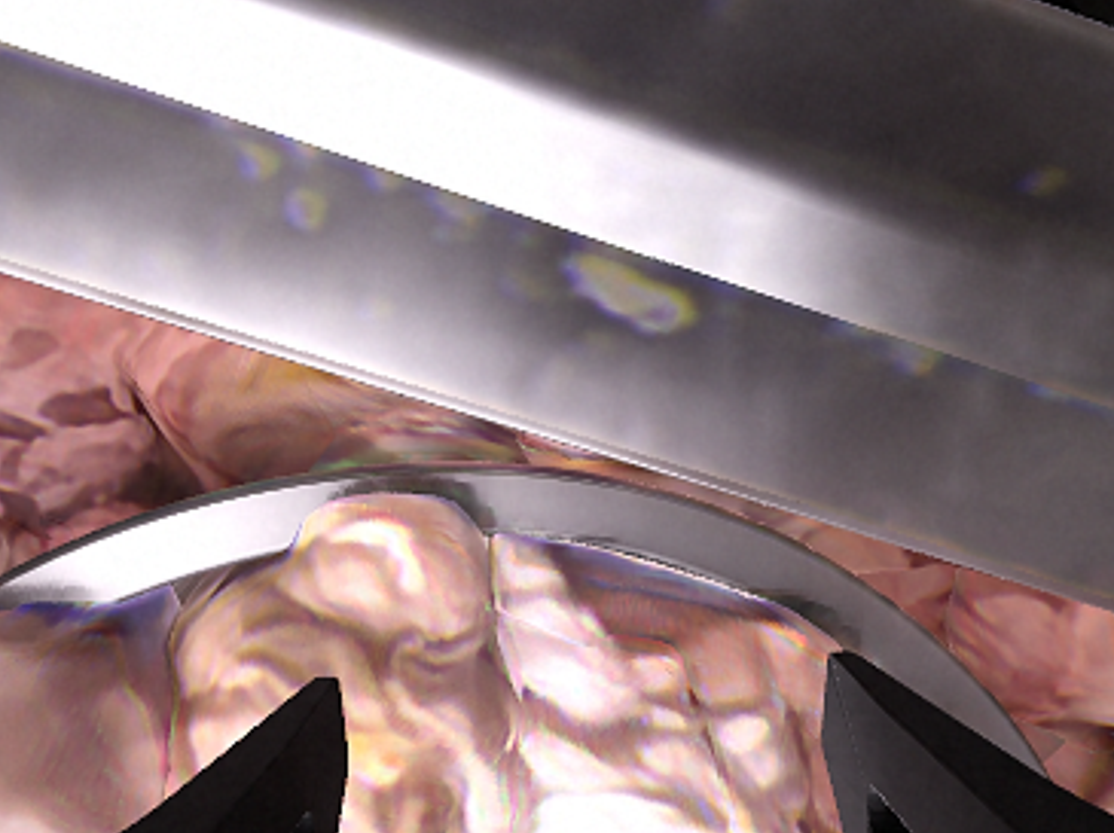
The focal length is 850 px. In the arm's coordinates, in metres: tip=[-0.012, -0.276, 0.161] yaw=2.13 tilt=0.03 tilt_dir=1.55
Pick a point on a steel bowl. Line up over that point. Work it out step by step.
Steel bowl: at (123, 572)
Where the gripper would land: (559, 414)
Error right in the image: about -0.095 m
Error up in the image: about -0.029 m
Image right, in the arm's axes = (cos(yaw), sin(yaw)) = (cos(2.13), sin(2.13)) = (-0.531, 0.848)
Image up, in the arm's axes = (-sin(yaw), cos(yaw)) = (-0.848, -0.531)
Move = error right * image right + error up * image up = -0.095 * (-0.531, 0.848) + (-0.029) * (-0.848, -0.531) = (0.075, -0.065) m
New position = tip + move = (-0.012, -0.276) + (0.075, -0.065) = (0.063, -0.341) m
Length of the move = sqrt(0.075^2 + (-0.065)^2) = 0.099 m
Lined up already (within 0.02 m)? 0.099 >= 0.02, so no
